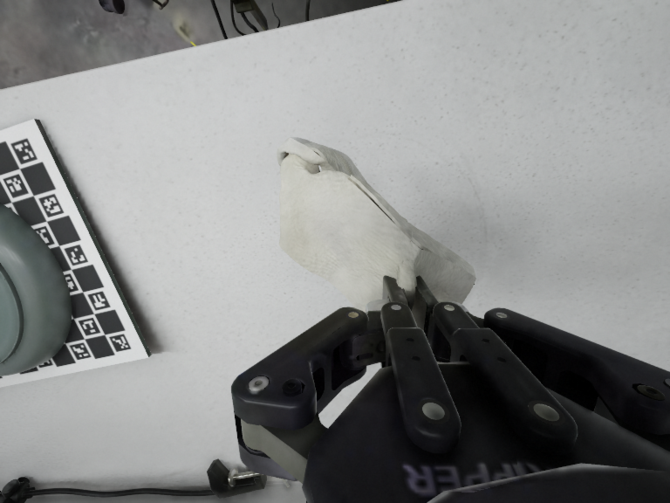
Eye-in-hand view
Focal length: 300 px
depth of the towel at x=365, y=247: 167 mm
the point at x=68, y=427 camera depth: 489 mm
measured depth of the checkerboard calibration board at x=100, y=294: 370 mm
